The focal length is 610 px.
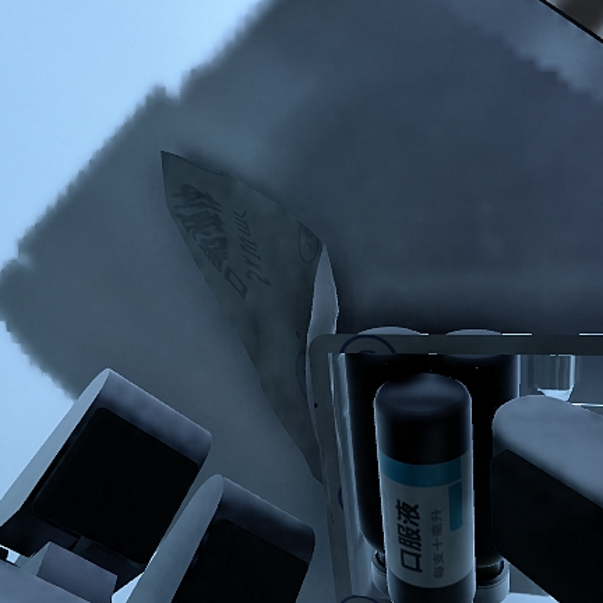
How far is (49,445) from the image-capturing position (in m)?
0.109

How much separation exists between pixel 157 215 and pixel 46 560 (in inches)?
4.45

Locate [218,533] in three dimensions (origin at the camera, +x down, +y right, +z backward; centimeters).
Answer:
(4.1, -1.4, -10.8)

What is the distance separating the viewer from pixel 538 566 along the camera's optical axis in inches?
3.74

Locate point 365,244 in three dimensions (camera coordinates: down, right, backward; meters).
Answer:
(-0.012, 0.014, -0.133)

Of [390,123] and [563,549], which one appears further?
[390,123]

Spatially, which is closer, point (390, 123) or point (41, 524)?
point (41, 524)

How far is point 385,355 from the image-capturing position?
0.120 metres

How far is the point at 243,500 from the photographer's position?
0.116 m

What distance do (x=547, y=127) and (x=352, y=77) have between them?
0.040 meters

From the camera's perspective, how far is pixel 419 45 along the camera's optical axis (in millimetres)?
117

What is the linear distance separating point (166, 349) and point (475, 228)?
0.081 meters

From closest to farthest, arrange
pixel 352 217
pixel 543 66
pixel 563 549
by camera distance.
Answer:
pixel 563 549 < pixel 543 66 < pixel 352 217

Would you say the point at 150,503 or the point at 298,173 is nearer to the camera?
the point at 150,503

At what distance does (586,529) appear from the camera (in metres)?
0.082

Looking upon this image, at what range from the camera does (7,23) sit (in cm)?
14.0

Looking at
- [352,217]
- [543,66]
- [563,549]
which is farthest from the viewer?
[352,217]

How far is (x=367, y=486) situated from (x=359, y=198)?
0.202 feet

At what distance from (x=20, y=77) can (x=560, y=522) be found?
142 millimetres

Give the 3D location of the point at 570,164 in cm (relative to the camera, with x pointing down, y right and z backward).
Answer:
(-2.7, 5.2, -11.6)

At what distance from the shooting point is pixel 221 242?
0.453 feet

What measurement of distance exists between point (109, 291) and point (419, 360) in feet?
0.263

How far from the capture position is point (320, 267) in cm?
12.9
